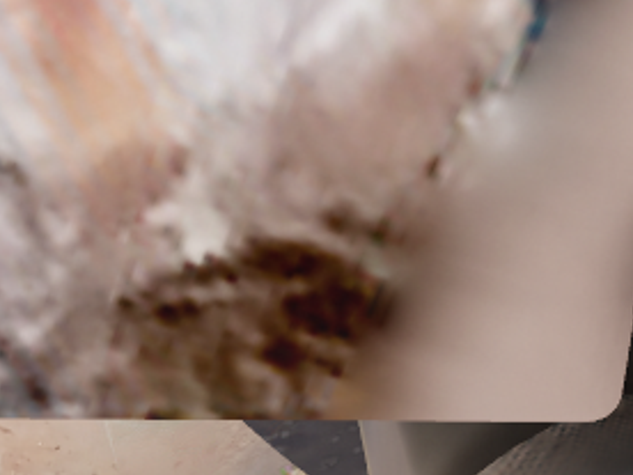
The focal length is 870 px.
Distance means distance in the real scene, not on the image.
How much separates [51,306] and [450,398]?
0.039 meters

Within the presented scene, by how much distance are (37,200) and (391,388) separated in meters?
0.038

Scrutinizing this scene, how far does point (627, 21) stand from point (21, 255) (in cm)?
5.7

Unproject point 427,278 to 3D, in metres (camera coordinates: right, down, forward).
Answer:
(0.010, 0.004, 0.082)

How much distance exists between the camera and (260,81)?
7.3 cm

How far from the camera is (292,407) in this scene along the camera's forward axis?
0.284ft

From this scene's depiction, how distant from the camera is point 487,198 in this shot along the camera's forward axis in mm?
79

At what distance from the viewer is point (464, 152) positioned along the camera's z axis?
77 mm

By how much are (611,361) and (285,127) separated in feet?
0.128

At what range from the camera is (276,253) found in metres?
0.080

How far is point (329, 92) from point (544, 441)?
74 millimetres

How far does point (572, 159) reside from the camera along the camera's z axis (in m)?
0.078

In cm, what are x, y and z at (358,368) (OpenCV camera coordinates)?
(0.4, 1.2, 8.5)

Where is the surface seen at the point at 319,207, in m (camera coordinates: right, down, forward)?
(0.000, -0.003, 0.078)

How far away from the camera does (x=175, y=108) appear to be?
7.4 centimetres

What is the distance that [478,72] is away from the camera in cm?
7.4

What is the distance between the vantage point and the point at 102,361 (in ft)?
0.273
